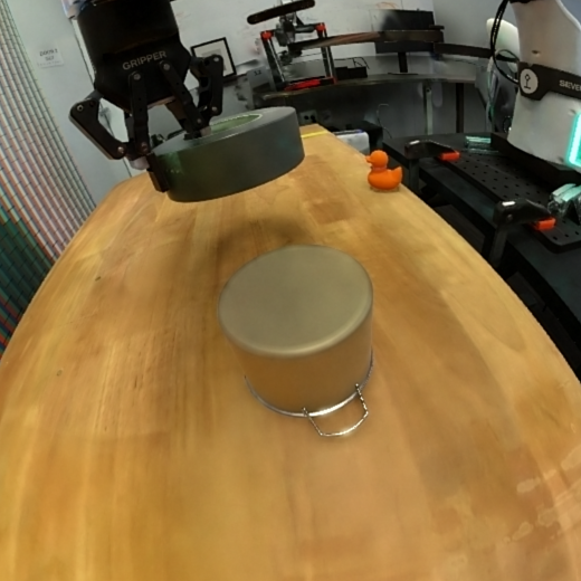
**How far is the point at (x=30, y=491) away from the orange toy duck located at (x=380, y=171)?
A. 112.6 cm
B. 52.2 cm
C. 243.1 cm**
B. 52.2 cm

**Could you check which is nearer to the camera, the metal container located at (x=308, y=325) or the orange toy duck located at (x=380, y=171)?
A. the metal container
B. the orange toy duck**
A. the metal container

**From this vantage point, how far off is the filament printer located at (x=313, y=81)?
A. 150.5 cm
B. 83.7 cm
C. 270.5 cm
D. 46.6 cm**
A. 150.5 cm

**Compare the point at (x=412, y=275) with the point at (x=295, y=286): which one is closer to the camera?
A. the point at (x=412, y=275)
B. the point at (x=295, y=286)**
B. the point at (x=295, y=286)

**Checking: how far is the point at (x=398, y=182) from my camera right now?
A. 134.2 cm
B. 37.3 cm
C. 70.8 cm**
B. 37.3 cm

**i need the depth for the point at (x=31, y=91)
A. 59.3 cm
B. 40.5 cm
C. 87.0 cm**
A. 59.3 cm

